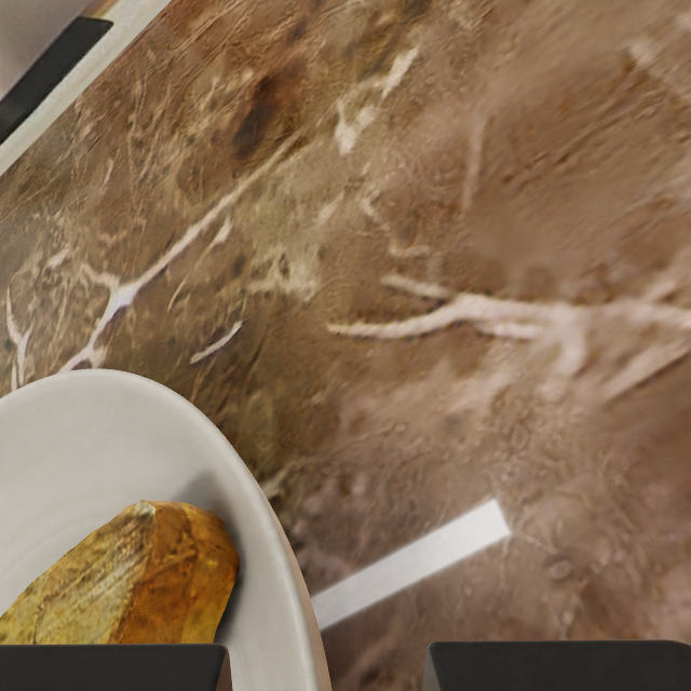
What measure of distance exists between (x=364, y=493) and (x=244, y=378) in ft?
0.222

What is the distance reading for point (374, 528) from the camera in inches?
7.73

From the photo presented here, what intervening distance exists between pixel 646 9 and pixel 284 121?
13.8 cm

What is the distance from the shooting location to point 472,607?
173 millimetres

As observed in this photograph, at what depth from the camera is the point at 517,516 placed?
175mm

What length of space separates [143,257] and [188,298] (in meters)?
0.044

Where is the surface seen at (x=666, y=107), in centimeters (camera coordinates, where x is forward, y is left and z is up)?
(19.3, -8.5, 6.3)

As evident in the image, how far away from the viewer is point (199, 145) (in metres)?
0.322

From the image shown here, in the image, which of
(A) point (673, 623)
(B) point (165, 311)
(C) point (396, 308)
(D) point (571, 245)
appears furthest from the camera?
(B) point (165, 311)

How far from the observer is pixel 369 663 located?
18.2 cm

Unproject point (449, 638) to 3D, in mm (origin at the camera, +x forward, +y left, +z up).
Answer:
(173, -25, -70)

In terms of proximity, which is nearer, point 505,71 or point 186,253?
point 505,71

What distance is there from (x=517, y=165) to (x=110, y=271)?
0.631 feet

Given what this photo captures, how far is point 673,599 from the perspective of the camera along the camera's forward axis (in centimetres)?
14.9

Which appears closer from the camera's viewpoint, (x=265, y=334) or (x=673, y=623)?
(x=673, y=623)

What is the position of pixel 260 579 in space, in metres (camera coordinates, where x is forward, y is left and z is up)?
(0.196, 0.023, -0.063)

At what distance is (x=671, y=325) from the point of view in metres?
0.170

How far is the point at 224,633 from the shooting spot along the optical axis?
0.204 m

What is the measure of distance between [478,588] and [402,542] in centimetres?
2.5

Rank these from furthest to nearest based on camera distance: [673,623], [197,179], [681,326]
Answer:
[197,179] → [681,326] → [673,623]

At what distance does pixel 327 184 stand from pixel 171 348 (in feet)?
0.283

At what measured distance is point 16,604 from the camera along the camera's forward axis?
21.1 cm

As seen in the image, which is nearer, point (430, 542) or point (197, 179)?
point (430, 542)
